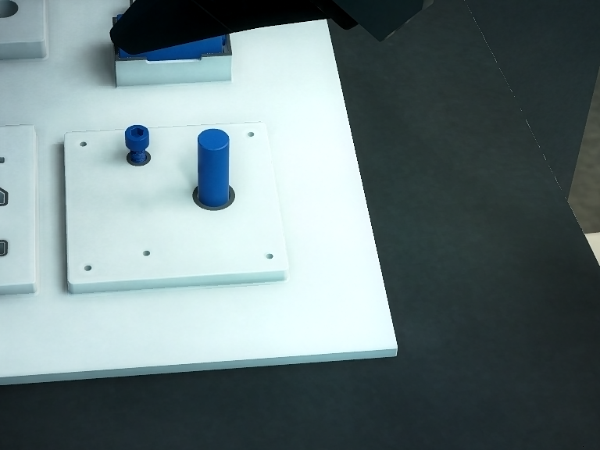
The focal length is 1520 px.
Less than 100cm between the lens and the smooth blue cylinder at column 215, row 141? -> Yes.
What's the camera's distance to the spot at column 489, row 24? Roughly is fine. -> Around 117cm.
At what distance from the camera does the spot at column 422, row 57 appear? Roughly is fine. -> Around 90cm.
